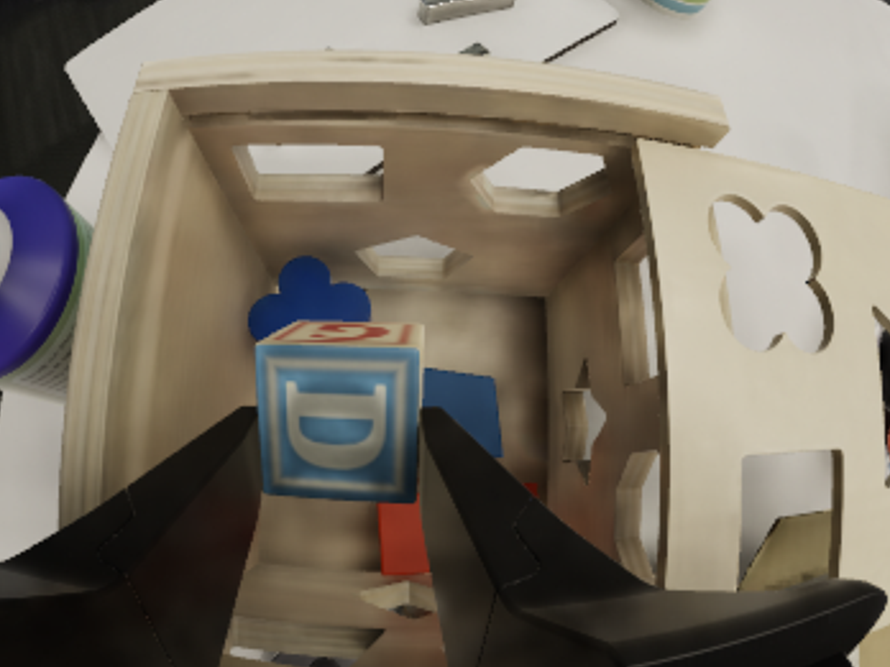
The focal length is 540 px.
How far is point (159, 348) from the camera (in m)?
0.111
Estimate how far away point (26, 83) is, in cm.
121.8
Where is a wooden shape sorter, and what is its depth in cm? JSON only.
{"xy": [566, 256], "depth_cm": 18.8}
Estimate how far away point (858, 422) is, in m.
0.095
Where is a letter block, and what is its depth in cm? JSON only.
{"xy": [331, 382], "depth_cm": 9.1}
